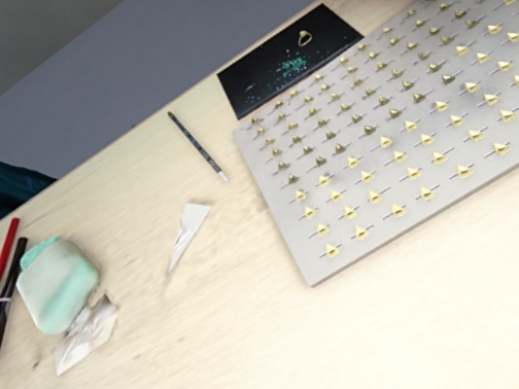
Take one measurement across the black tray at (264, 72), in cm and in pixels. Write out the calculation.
Actual size ≈ 17.6 cm
Edges: (227, 98), (343, 20)
Apparent size = √((343 − 227)² + (98 − 20)²) = 140 px
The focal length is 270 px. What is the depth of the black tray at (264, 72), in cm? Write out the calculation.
Depth = focal length × actual size ÷ apparent size = 270 × 17.6 ÷ 140 = 33.9 cm
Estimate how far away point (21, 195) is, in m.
0.775
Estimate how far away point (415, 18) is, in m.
0.282
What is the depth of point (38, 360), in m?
0.291
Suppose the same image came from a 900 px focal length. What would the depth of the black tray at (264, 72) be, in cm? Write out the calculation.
Depth = focal length × actual size ÷ apparent size = 900 × 17.6 ÷ 140 = 113.1 cm
